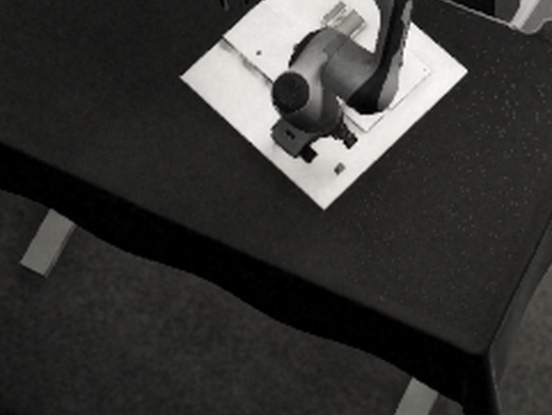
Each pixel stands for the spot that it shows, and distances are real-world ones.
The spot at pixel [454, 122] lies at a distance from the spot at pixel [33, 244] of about 4 feet.
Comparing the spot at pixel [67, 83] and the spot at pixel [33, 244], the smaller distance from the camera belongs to the spot at pixel [67, 83].
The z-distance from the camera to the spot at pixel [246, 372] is 15 feet.
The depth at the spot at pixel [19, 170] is 13 feet.
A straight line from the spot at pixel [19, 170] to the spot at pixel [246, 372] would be 3 feet long.
